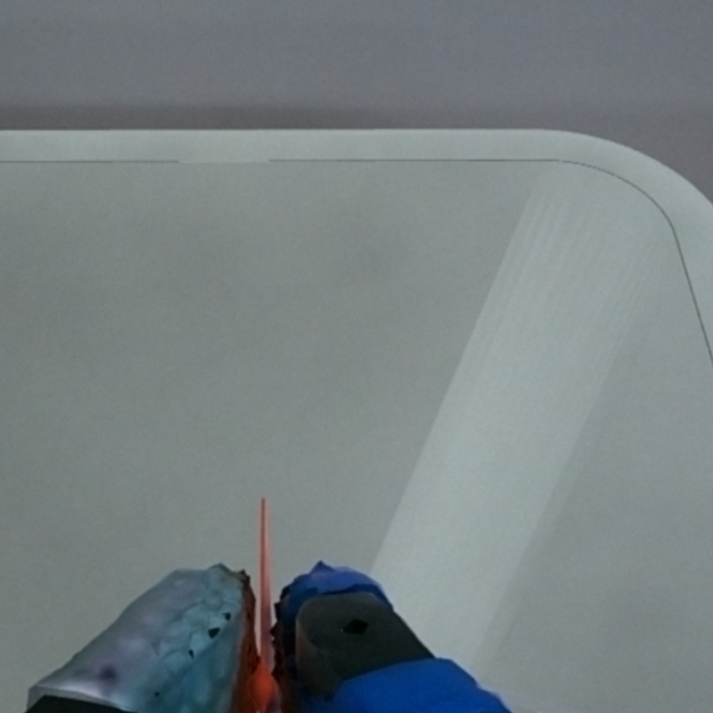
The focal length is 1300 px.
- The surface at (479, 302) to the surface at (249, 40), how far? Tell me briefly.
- Straight line: 10.5 in.
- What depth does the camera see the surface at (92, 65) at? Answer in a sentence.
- The surface at (92, 65) sits about 24.3 in away.
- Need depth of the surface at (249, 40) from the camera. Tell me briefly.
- 24.1 in from the camera.
